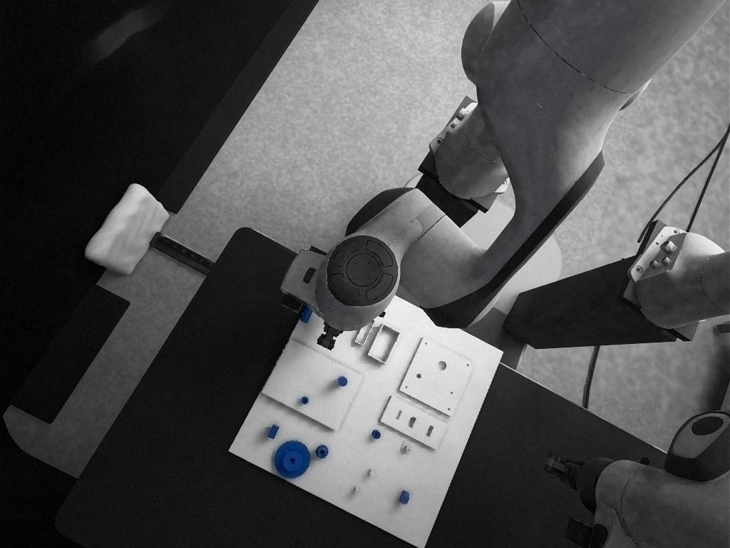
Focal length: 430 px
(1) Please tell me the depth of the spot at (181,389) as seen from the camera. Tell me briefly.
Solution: I'd estimate 75.7 centimeters.
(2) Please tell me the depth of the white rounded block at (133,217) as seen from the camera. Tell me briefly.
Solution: I'd estimate 144.5 centimeters.
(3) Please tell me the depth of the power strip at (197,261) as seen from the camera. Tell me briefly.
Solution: I'd estimate 162.8 centimeters.
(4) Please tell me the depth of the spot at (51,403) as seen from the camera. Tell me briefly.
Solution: I'd estimate 148.1 centimeters.
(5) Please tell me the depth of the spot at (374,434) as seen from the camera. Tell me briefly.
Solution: I'd estimate 76.5 centimeters.
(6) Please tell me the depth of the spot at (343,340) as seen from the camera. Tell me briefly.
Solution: I'd estimate 80.5 centimeters.
